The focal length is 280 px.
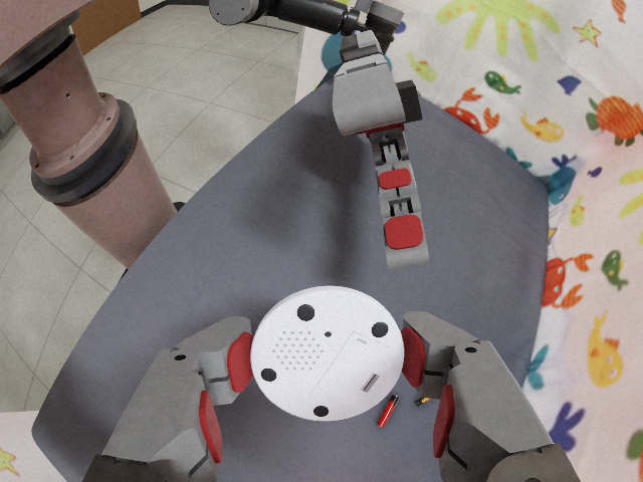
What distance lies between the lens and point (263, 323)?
5.53 inches

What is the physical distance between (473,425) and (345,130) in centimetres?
13.7

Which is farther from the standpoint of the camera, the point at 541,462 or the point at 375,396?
the point at 375,396

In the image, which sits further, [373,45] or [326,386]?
[373,45]

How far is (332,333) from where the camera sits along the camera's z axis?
0.142 meters

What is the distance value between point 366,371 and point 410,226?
123 millimetres

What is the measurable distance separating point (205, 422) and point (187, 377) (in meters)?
0.024

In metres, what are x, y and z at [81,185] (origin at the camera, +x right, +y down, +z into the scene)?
(-0.256, -0.060, 0.215)

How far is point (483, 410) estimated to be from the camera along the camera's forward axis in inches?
2.72

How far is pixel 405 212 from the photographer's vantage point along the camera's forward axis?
241 millimetres

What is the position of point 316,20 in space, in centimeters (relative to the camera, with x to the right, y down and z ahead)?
(-0.8, -38.1, 37.5)

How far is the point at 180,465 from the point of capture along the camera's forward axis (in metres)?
0.060

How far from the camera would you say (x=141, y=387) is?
0.272 feet

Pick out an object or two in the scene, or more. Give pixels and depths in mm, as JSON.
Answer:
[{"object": "white battery compartment cover", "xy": [356, 372], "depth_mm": 144}]

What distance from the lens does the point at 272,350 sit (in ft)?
0.469

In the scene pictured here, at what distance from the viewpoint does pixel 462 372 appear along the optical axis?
0.093 m

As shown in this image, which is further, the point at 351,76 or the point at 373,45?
the point at 373,45

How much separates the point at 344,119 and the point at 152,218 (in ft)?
1.164
